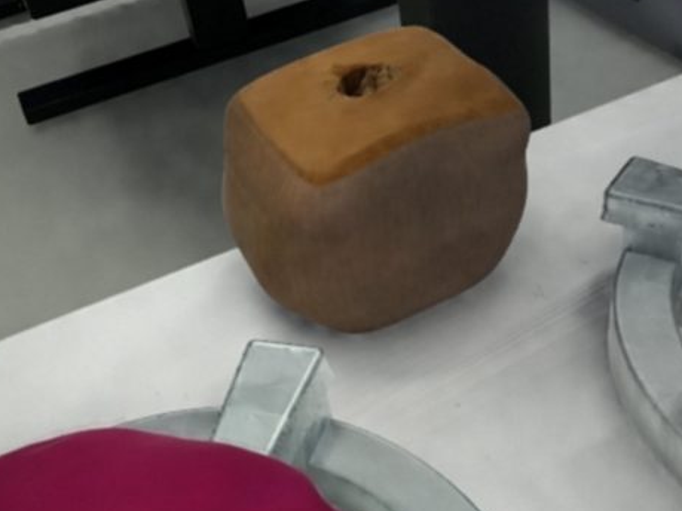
What's the range from the camera to the orange brown block near (398, 228)? Report lengths in cm. Return JSON.
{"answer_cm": 20.2}
Quick check: how far is the spot at pixel (455, 336) from the orange brown block near (398, 228)? Report lengths in cm. Return JSON.
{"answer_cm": 3.8}
Please tell me whether the spot at pixel (297, 361) or the spot at pixel (455, 336) is farther from the camera. Return JSON.
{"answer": "spot at pixel (455, 336)"}
Which has more distance from the camera: the spot at pixel (275, 269) or the spot at pixel (268, 415)? Return JSON.
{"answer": "spot at pixel (275, 269)"}
